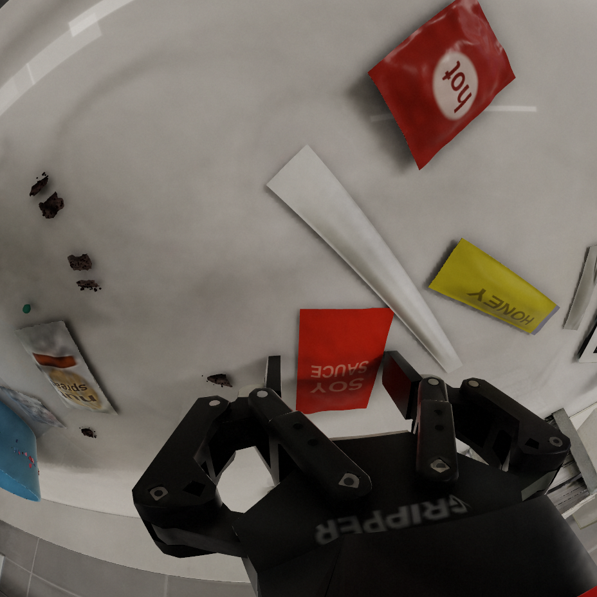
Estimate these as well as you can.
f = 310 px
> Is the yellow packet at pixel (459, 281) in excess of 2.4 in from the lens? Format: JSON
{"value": true}
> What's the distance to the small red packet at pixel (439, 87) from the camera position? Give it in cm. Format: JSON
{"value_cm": 8}
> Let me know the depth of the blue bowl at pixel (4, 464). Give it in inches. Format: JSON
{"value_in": 6}
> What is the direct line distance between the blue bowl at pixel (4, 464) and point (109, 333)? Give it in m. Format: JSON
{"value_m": 0.19}
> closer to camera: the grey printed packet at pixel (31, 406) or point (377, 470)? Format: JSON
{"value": "point (377, 470)"}
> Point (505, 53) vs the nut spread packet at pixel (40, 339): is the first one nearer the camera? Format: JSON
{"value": true}
